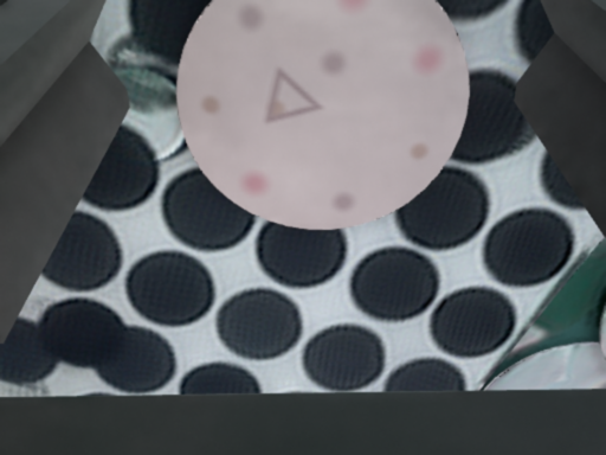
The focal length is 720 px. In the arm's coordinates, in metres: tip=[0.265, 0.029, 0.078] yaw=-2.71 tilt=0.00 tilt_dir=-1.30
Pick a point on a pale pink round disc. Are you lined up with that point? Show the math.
Pale pink round disc: at (388, 85)
Spot straight below the gripper: (319, 15)
Gap right in the image ≈ 0.012 m
Gap up in the image ≈ -0.012 m
Image right, in the arm's axes = (cos(yaw), sin(yaw)) = (cos(-2.71), sin(-2.71)) = (-0.908, -0.418)
Image up, in the arm's axes = (-sin(yaw), cos(yaw)) = (0.418, -0.908)
Move = gap right × image right + gap up × image up = 0.012 × (-0.908, -0.418) + (-0.012) × (0.418, -0.908) = (-0.016, 0.006) m
Target = tip + move = (0.265, 0.029) + (-0.016, 0.006) = (0.249, 0.035) m
Distance to move = √((-0.016)² + 0.006²) = 0.017 m
Lined up (within 0.02 m)? 0.017 < 0.02, so yes
